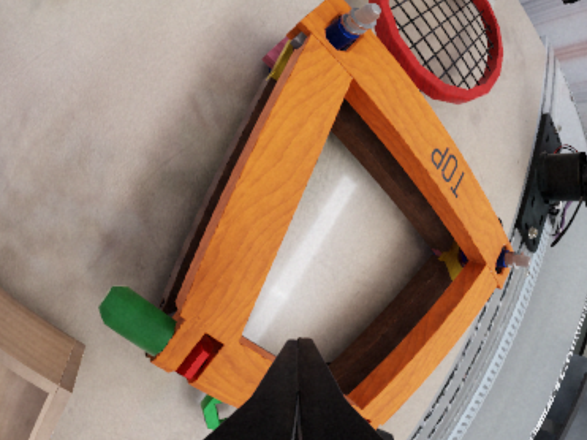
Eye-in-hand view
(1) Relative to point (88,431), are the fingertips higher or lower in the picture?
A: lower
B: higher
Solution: B
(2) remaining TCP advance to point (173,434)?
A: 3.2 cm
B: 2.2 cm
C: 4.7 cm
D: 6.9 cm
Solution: A
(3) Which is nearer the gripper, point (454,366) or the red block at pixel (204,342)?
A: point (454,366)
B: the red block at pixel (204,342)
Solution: B
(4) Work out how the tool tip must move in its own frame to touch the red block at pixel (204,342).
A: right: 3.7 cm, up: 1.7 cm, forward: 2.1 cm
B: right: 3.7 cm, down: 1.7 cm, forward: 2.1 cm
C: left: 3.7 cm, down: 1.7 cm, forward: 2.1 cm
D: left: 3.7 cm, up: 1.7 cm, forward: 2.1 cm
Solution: C
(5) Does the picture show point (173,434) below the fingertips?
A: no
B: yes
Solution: B
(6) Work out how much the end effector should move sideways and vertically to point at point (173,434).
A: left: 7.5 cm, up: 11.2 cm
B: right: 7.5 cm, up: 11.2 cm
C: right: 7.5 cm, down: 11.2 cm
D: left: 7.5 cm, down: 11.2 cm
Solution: D
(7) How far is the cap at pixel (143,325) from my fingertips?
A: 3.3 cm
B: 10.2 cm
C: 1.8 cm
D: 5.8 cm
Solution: D
